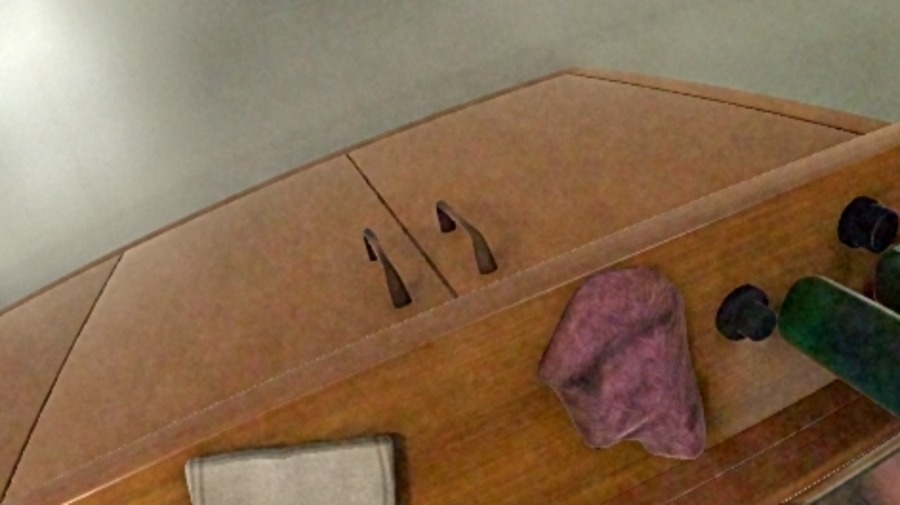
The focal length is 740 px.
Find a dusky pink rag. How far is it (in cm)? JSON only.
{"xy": [618, 359], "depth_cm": 36.9}
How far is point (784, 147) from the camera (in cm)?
56.8
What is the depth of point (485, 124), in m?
0.919
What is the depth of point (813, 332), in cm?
39.1
